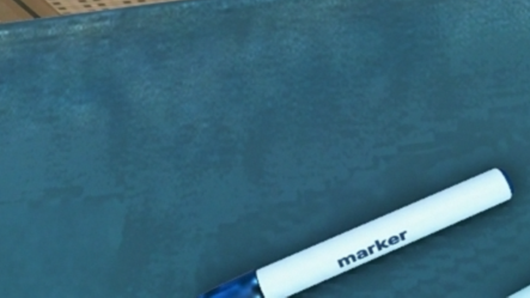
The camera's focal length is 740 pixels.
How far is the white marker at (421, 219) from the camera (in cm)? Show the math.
True size ≈ 10.8 cm
Endpoints: (260, 288), (510, 181)
Size in pixels = √((510 − 260)² + (288 − 181)²) = 272 px
Distance from the camera = focal length × true size ÷ size in pixels = 740 × 10.8 ÷ 272 = 29.4 cm
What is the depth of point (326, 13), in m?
0.344
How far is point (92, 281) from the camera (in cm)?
32.0
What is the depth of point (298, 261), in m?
0.294
